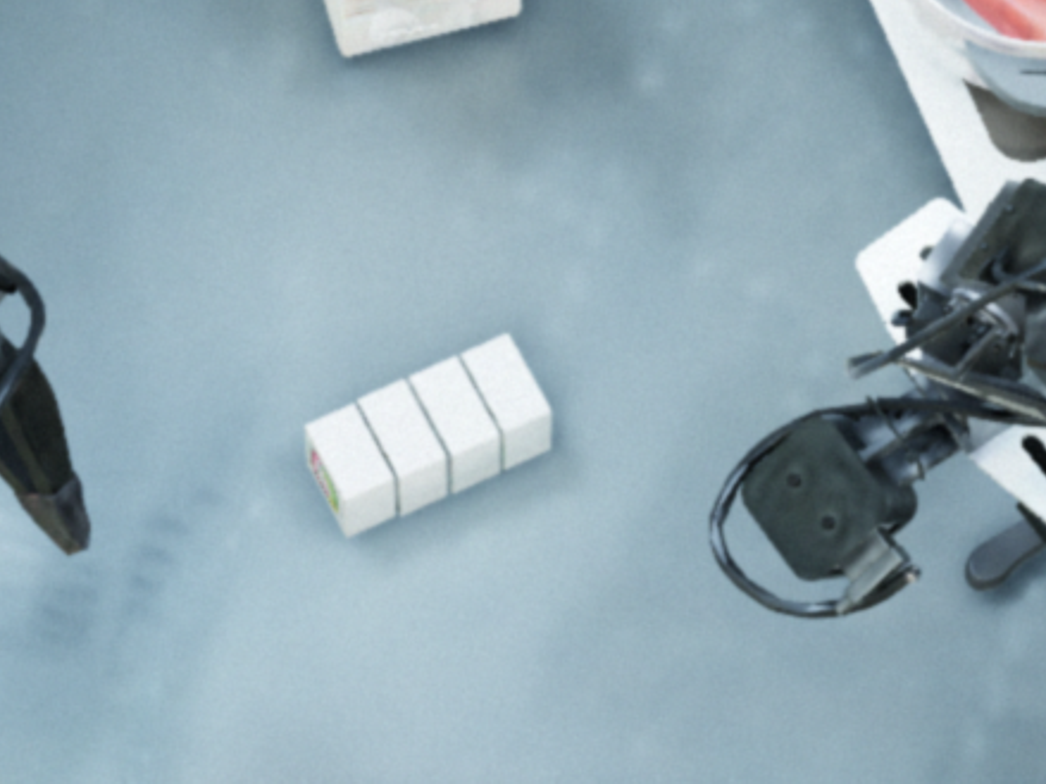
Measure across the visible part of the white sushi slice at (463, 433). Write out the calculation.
True size ≈ 5.0 cm
Edge pixels: (436, 364), (481, 480)
Size in pixels = √((481 - 436)² + (480 - 364)²) = 124 px
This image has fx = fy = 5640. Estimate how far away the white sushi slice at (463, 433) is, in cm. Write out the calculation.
Distance from the camera = focal length × true size / size in pixels = 5640 × 5.0 / 124 = 227.4 cm
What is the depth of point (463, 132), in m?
2.28
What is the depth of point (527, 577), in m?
2.18
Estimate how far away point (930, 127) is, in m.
2.24
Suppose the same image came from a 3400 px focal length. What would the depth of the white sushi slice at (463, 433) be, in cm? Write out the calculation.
Distance from the camera = focal length × true size / size in pixels = 3400 × 5.0 / 124 = 137.1 cm
